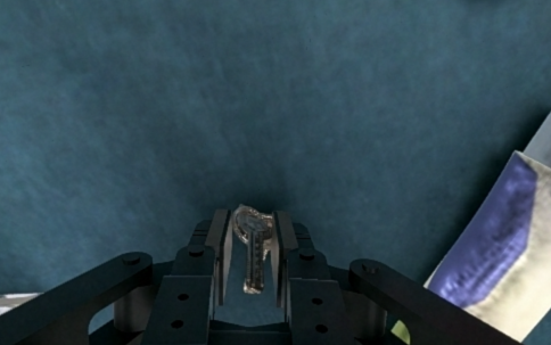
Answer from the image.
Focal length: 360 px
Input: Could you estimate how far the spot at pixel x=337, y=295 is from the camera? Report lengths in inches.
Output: It's roughly 3.4 inches from the lens.
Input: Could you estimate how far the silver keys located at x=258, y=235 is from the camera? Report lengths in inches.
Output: It's roughly 5.9 inches from the lens.
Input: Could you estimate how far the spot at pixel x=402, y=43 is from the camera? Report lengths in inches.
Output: It's roughly 5.3 inches from the lens.
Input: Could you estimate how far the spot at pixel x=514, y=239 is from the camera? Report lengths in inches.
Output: It's roughly 5.4 inches from the lens.
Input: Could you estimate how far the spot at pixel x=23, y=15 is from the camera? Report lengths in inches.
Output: It's roughly 4.9 inches from the lens.
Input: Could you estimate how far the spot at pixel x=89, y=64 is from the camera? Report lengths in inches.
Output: It's roughly 5.2 inches from the lens.
